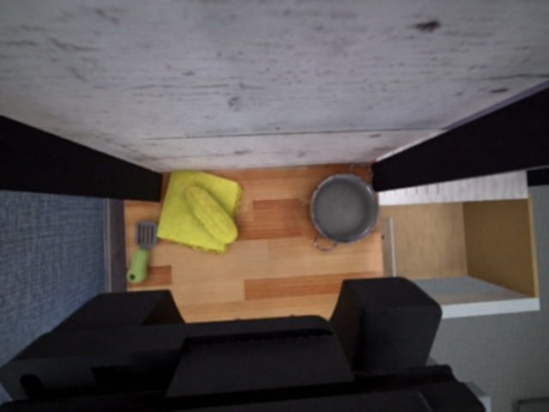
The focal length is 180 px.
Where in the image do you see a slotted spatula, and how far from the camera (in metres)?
(139, 260), 0.249 metres

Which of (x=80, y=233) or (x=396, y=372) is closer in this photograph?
(x=396, y=372)

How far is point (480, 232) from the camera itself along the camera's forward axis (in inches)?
15.42

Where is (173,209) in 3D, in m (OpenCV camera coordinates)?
(-0.150, 0.004, 0.261)

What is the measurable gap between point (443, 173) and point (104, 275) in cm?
44.5

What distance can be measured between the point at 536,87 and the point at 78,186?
0.486 m

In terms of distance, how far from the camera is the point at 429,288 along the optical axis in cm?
122.8

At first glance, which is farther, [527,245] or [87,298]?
[527,245]

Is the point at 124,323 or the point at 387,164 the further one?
the point at 387,164

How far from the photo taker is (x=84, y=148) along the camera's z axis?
148 mm

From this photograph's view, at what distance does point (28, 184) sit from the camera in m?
0.111

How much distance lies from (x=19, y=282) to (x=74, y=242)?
5.8 centimetres

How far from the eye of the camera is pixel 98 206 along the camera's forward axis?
0.254 m

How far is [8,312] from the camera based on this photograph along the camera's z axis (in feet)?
0.531

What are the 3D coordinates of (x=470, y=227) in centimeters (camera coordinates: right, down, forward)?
(45.9, 4.9, 41.1)

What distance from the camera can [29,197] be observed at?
0.180 m

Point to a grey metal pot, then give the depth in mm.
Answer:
(337, 198), 281 mm

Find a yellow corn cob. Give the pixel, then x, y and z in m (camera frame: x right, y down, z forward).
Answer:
[202, 210], at (-0.096, 0.006, 0.236)

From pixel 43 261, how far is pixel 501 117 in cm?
43.7

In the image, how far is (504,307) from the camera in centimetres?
31.2
